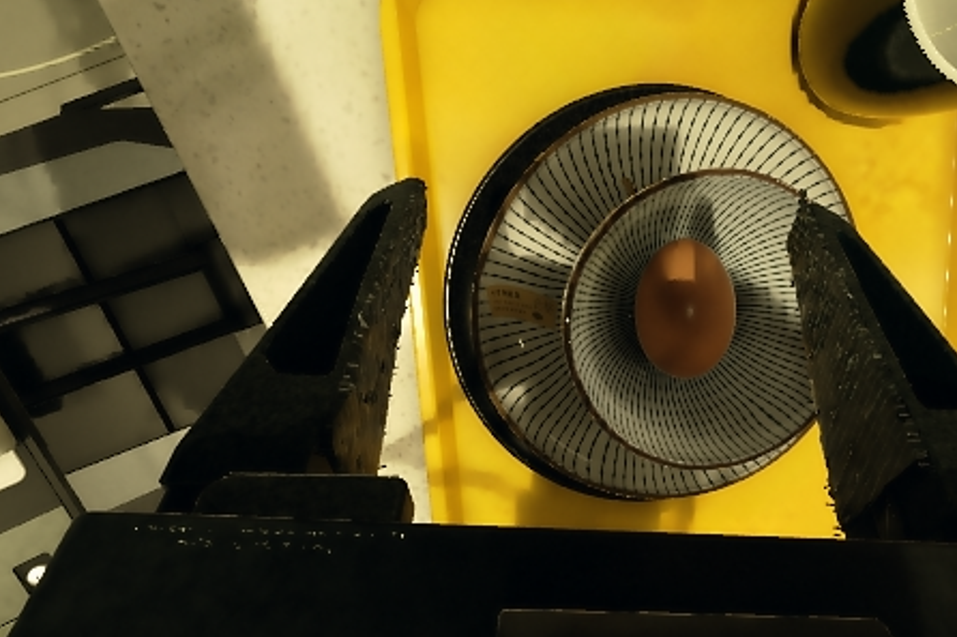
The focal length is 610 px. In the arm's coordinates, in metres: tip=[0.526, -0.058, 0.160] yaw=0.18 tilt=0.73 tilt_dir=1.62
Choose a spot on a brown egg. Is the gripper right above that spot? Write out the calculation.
Brown egg: at (666, 316)
Going straight down, the gripper lands at: (538, 236)
Offset right in the picture ≈ 0.049 m
Offset up in the picture ≈ -0.029 m
Picture right, in the arm's axes = (cos(yaw), sin(yaw)) = (cos(0.18), sin(0.18)) = (0.984, 0.179)
Picture up, in the arm's axes = (-sin(yaw), cos(yaw)) = (-0.179, 0.984)
Move = offset right · picture right + offset up · picture up = 0.049 · (0.984, 0.179) + (-0.029) · (-0.179, 0.984) = (0.053, -0.020) m
New position = tip + move = (0.526, -0.058) + (0.053, -0.020) = (0.579, -0.078) m
Distance to move = √(0.053² + (-0.020)²) = 0.057 m
Lined up (within 0.02 m)? 0.057 ≥ 0.02, so no
